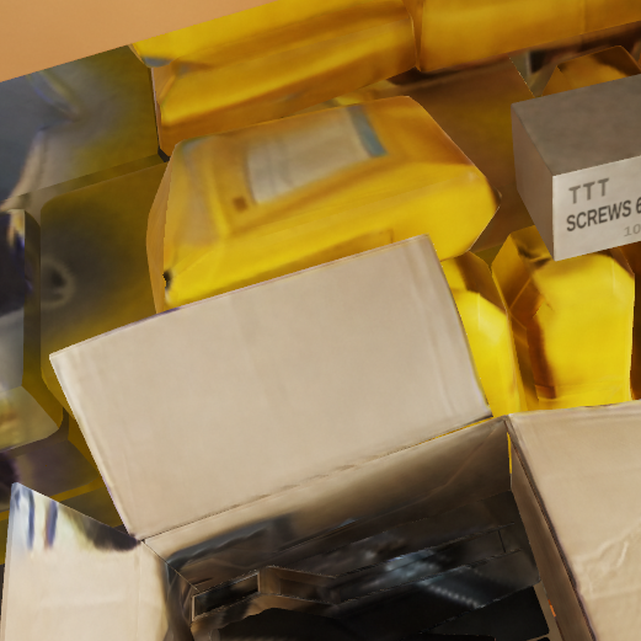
**Is the spot at (628, 530) less than 20 inches away from where the picture was taken?**
No

**distance from camera to the spot at (112, 384)? Use inches.**
28.7 inches

**Work out how far the spot at (538, 318) is from the spot at (185, 599). Use inches.**
15.7 inches

**Which one is more distant from the lens: the spot at (293, 302) or the spot at (12, 506)?**
The spot at (293, 302)

**If I'm looking through this camera, how far away is the spot at (185, 599)? Use inches.**
32.8 inches

**If you stretched a string from the spot at (12, 506) straight to the spot at (112, 384), how long would it be? Use inches.**
5.4 inches

**Measure the straight-line distance from the spot at (149, 610) to the spot at (628, 530). Use inches.**
15.0 inches

